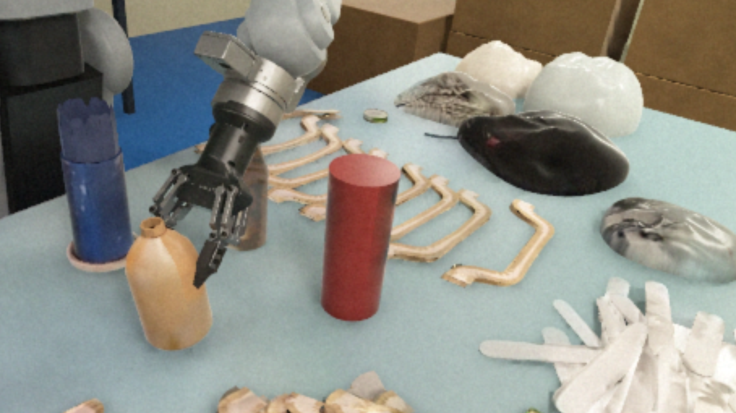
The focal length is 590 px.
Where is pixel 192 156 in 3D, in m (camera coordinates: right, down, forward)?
(-0.303, -0.087, 1.019)

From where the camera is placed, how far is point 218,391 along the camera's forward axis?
58.6 cm

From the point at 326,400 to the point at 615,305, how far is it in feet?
1.317

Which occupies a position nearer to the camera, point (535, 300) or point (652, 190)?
point (535, 300)

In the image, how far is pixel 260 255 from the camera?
790 mm

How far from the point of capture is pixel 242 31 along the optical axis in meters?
0.633

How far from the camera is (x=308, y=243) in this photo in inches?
32.48

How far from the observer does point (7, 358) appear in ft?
1.950

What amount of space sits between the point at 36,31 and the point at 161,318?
48.7 cm

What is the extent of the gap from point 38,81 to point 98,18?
14.6 centimetres

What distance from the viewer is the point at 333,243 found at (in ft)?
2.135

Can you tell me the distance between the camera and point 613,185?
3.542ft

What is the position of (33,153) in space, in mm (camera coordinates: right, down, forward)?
(-500, -80, 884)

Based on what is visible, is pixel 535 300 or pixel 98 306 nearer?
pixel 98 306

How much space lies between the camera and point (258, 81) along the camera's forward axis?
0.605 meters

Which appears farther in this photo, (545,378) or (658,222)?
(658,222)

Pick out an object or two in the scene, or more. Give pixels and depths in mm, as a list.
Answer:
- blue cylinder (89,177): 670 mm
- black cloth (568,148): 1082 mm
- handle (446,245): 836 mm
- red cylinder (372,193): 606 mm
- glue squeeze bottle (159,277): 554 mm

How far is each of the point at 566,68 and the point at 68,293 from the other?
110.9 centimetres
